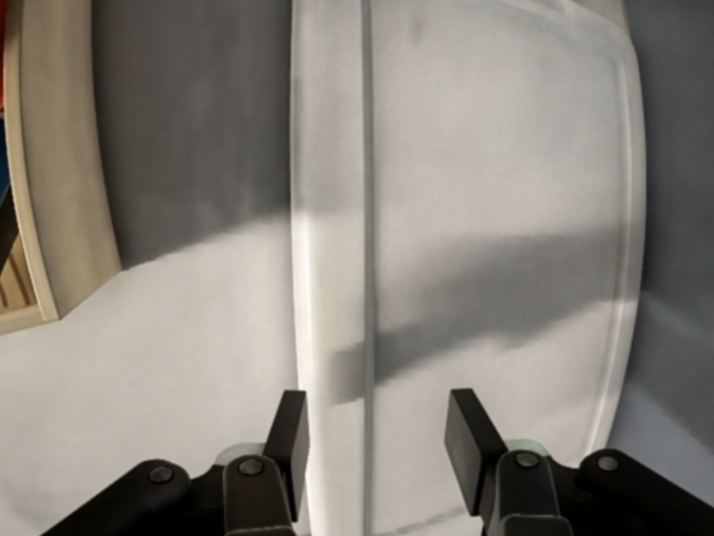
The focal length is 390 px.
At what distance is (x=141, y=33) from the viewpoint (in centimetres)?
10.6

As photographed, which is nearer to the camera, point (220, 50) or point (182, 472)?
point (182, 472)

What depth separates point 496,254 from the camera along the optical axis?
0.503 feet

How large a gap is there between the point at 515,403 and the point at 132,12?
0.234 meters

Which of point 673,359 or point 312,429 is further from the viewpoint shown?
point 673,359

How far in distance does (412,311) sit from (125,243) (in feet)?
0.350

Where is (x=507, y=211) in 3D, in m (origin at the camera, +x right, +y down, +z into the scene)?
(0.062, -0.023, 0.152)

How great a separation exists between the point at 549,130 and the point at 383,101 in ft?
0.268

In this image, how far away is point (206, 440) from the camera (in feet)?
0.450

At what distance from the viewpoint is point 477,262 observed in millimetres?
151

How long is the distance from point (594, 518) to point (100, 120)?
0.595ft

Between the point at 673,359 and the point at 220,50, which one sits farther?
the point at 673,359

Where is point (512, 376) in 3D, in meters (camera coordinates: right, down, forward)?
(0.073, 0.051, 0.168)

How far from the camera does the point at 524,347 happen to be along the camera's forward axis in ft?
0.549

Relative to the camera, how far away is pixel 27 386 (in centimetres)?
11.0

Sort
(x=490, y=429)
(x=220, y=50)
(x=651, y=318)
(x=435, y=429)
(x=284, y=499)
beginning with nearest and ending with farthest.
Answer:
(x=284, y=499) < (x=490, y=429) < (x=220, y=50) < (x=435, y=429) < (x=651, y=318)

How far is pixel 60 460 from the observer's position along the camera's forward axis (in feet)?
0.385

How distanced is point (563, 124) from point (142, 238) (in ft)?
0.598

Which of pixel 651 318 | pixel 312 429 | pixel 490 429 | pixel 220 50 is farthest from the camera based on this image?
pixel 651 318

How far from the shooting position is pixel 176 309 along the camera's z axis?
0.127 meters

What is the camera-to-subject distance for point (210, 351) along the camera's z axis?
0.436 ft

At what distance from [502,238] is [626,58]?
141 millimetres

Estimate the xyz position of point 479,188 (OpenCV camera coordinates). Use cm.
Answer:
(4.8, -3.1, 14.6)
